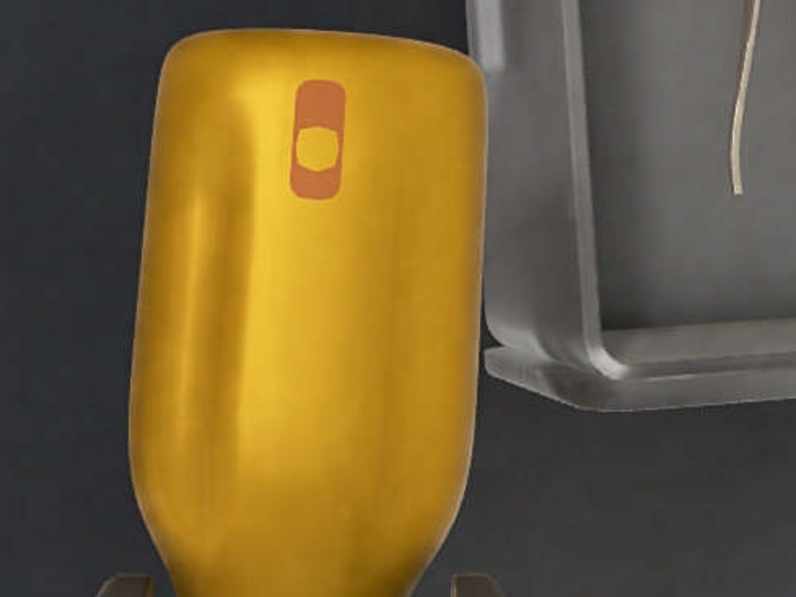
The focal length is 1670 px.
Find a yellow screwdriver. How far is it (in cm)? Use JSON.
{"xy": [279, 244], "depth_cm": 12.4}
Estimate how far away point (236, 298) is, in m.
0.124
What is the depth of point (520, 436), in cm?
26.6
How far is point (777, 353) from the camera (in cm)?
17.6
